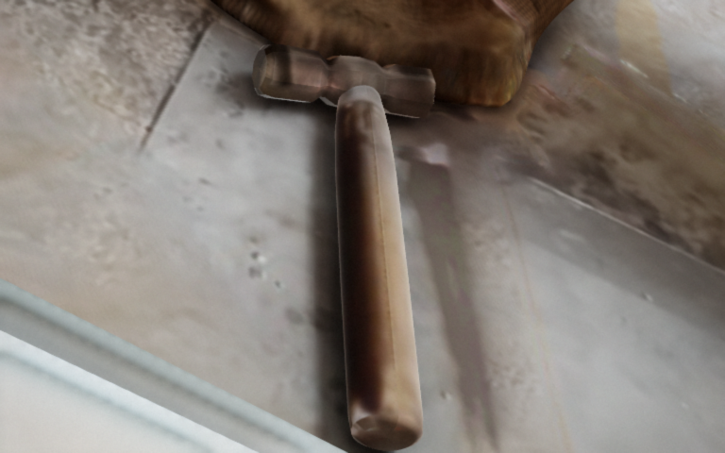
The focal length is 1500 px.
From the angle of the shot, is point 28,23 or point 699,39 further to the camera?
point 699,39

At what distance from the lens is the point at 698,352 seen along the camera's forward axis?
83.9cm

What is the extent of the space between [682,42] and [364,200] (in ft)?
1.246

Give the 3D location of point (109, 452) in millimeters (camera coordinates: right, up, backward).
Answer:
(-92, -82, -544)

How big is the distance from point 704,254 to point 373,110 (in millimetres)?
229

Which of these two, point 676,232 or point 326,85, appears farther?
point 676,232

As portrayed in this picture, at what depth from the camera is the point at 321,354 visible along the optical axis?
28.65 inches

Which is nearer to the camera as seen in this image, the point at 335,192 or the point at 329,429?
the point at 329,429

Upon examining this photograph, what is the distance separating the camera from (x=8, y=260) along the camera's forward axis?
691 millimetres

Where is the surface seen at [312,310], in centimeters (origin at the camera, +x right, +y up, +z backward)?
(-2.5, -4.2, -74.5)

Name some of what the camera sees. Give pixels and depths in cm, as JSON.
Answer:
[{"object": "club hammer", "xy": [379, 338], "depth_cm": 71.0}]

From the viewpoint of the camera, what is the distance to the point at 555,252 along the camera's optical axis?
0.848 meters

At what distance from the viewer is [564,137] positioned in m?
0.926

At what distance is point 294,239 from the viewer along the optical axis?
0.773m

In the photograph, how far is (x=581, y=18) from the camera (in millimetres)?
1025

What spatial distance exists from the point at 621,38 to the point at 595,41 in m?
0.026

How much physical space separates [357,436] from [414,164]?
212 mm

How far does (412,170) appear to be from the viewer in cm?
84.7
